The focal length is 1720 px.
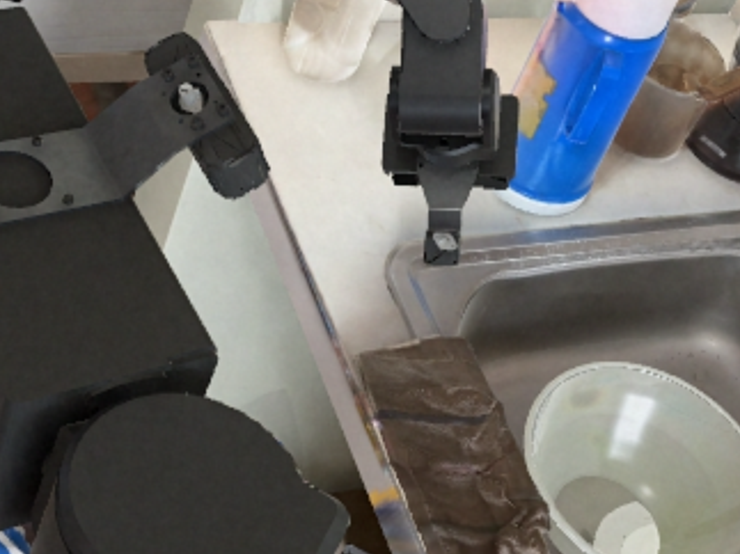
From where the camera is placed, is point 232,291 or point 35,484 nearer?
point 35,484

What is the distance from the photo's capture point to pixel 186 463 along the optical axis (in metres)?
0.820

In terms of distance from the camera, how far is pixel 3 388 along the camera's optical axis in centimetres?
81.4

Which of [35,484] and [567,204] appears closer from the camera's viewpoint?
[35,484]

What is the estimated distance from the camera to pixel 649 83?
1663 mm

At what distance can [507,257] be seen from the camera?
5.238ft

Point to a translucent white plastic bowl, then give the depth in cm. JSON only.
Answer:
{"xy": [672, 465], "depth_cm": 159.5}

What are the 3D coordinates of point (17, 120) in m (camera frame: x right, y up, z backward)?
(-0.189, 0.084, -0.926)

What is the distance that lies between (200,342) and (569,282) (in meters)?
0.834

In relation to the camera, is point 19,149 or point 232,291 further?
point 232,291

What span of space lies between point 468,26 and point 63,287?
0.426 m

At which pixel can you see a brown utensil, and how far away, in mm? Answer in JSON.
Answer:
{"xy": [720, 85], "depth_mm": 1632}

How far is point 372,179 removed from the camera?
1.608 metres

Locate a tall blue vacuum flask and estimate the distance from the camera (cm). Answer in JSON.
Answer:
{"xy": [569, 104], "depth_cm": 154.4}

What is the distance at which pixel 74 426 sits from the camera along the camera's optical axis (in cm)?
83.2

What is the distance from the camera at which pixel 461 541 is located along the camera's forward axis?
136.5 cm

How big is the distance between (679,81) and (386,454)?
54.8 centimetres

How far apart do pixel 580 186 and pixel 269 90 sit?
31.2cm

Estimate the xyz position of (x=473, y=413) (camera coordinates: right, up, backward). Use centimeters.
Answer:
(8.7, -11.4, -145.2)

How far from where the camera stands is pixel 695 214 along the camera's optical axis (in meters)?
1.711
